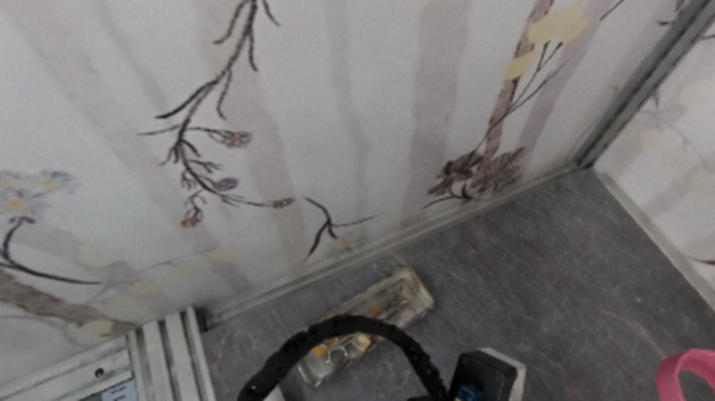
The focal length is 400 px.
1. Next: the point at 30,252 or the grey tray located at 400,288, which is closer to the camera? Return JSON.
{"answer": "point at 30,252"}
2. Roughly how far is the grey tray located at 400,288 from the point at 73,39 in the actual scene? [m] Return JSON.
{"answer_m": 0.478}
3. For the point at 245,130 and the point at 108,321, which is farther from the camera? Return JSON.
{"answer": "point at 108,321"}
4. i need the depth for the point at 73,39
[m] Return JSON.
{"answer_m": 0.251}
